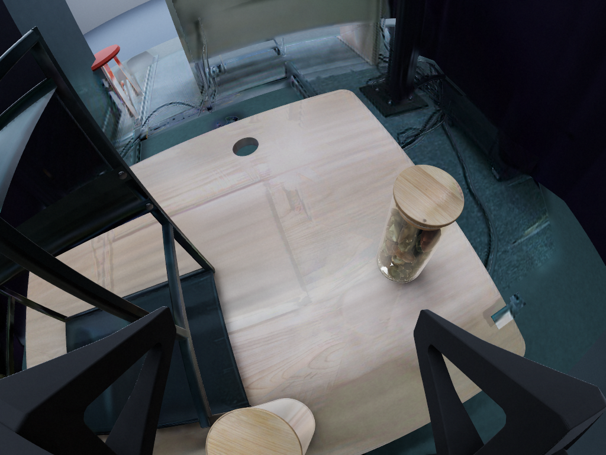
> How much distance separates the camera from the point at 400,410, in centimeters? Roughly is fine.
approx. 28 centimeters
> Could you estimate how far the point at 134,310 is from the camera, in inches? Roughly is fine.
approx. 6 inches
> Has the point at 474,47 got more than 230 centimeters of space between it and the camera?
no
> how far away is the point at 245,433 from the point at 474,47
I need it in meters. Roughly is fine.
approx. 1.55 meters
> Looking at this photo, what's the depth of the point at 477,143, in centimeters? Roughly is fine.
approx. 119 centimeters
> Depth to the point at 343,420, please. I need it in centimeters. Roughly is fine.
approx. 29 centimeters
